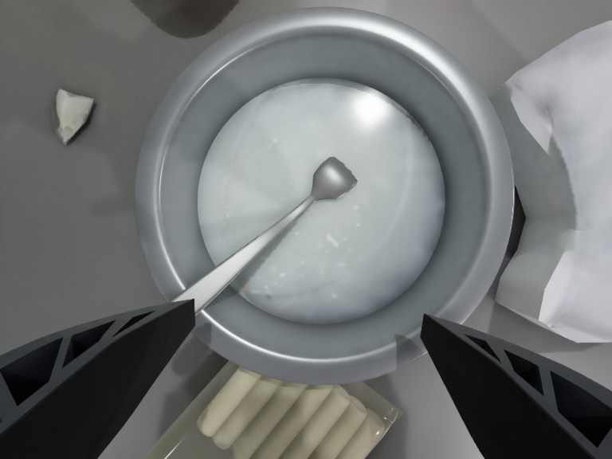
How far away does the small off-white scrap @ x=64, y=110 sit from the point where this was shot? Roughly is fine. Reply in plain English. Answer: The small off-white scrap @ x=64, y=110 lies at roughly 22 cm from the camera.
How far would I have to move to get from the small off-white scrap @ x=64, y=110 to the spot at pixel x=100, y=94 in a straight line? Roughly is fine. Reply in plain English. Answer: As the crow flies, the small off-white scrap @ x=64, y=110 to the spot at pixel x=100, y=94 is 3 cm.
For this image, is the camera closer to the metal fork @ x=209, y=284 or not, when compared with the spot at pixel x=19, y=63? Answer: yes
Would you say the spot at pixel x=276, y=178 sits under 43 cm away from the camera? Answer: yes
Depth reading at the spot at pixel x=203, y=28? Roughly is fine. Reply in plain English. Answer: Measured from the camera, the spot at pixel x=203, y=28 is 22 cm away.
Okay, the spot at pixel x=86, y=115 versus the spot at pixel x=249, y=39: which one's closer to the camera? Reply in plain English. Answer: Of the spot at pixel x=86, y=115 and the spot at pixel x=249, y=39, nearest the camera position is the spot at pixel x=249, y=39.
